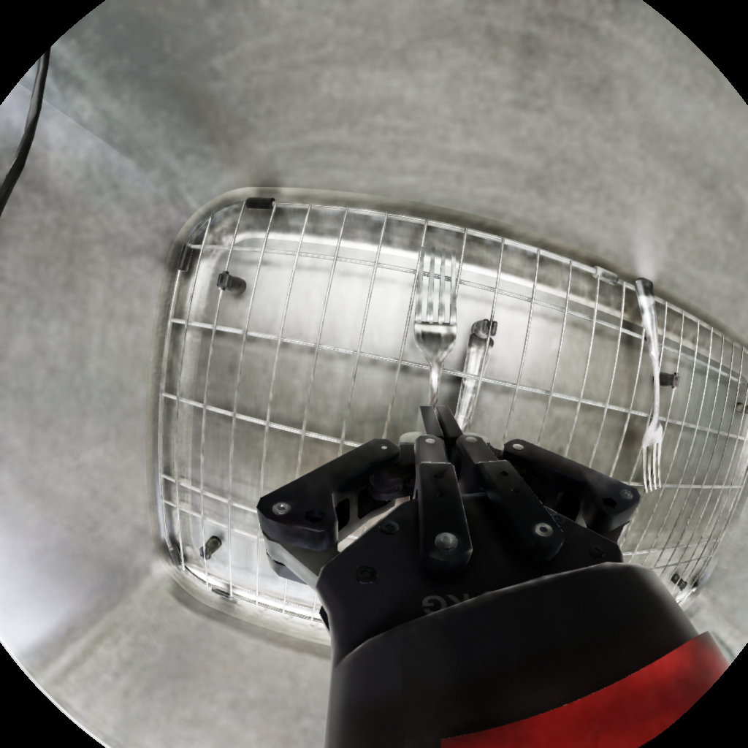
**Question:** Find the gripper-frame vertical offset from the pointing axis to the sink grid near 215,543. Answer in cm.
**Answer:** In the tool frame, the vertical correction needed to align with the sink grid near 215,543 is 14.7 centimeters down.

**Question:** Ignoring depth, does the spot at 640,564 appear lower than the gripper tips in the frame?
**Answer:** Yes.

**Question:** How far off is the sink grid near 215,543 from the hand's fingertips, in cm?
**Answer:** The separation between the fingertips and the sink grid near 215,543 measures 23.4 centimeters.

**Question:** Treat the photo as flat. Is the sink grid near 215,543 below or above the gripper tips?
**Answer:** In the photo, the sink grid near 215,543 is below the gripper tips.

